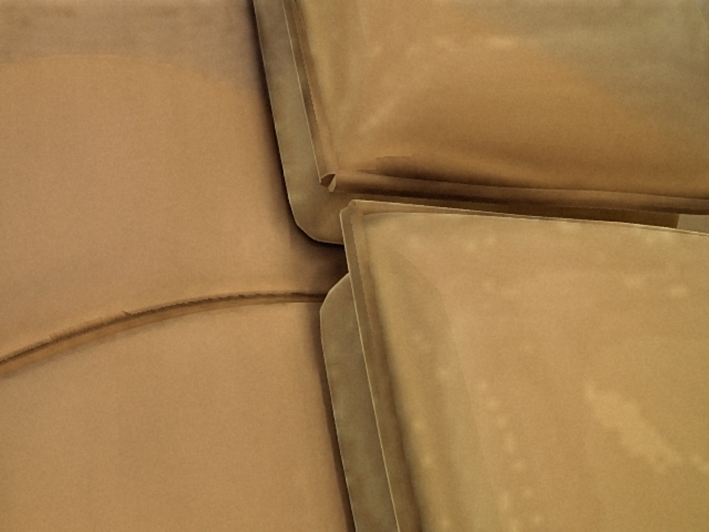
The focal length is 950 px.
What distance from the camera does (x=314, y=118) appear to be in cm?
38.0

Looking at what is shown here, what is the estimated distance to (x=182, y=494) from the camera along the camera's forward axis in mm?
374

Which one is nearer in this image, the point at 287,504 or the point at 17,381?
the point at 287,504

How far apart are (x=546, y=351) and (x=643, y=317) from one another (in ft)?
0.140

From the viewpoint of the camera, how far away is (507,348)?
12.59 inches

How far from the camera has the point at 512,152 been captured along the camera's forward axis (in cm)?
38.8

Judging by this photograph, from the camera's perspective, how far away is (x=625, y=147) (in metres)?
0.407

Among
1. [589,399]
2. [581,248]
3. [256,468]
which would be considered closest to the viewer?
[589,399]

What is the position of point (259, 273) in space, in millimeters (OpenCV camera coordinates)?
(-41, 3, 416)

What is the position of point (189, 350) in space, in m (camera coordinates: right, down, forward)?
(-0.070, 0.036, 0.405)

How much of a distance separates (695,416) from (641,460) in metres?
0.029

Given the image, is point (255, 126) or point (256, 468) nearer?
point (256, 468)

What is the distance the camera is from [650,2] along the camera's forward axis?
436 millimetres

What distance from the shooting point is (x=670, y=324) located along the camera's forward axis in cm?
33.9

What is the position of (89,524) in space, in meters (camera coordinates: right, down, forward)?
(-0.105, 0.103, 0.379)

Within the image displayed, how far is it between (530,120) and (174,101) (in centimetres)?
16.8

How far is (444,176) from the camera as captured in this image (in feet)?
1.256

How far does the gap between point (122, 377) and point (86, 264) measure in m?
0.053

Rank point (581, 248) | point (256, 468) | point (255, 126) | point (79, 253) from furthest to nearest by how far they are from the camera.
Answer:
point (255, 126) → point (79, 253) → point (256, 468) → point (581, 248)

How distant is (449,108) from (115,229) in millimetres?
156

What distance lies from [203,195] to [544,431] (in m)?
0.194

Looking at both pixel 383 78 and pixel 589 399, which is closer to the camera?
pixel 589 399

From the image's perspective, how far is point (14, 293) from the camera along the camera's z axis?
0.425m
